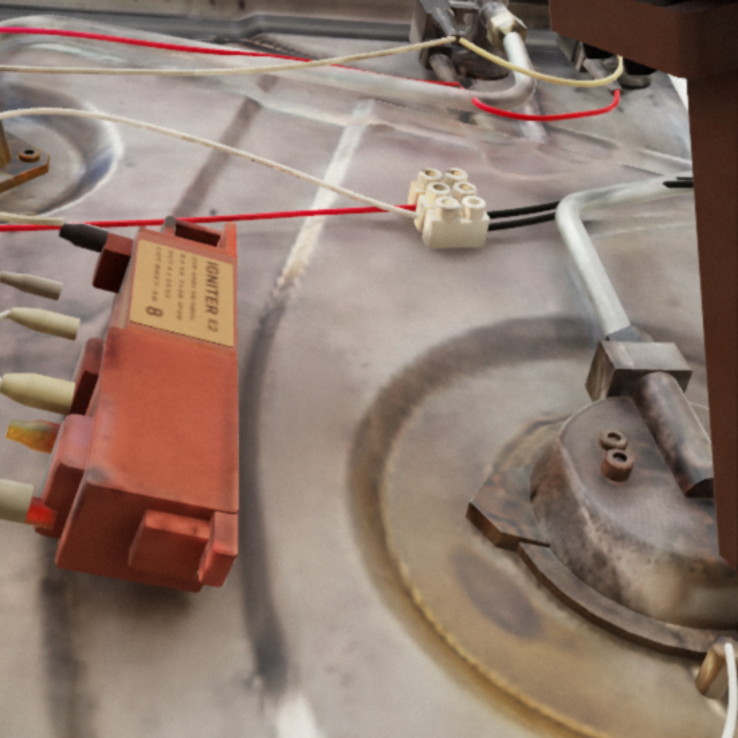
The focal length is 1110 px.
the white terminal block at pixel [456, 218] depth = 30.3 cm
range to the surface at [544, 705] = 20.2 cm
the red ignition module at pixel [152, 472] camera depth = 19.0 cm
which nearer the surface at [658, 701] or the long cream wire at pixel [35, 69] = the surface at [658, 701]
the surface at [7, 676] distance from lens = 18.5 cm
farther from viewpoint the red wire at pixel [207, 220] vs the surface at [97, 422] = the red wire at pixel [207, 220]
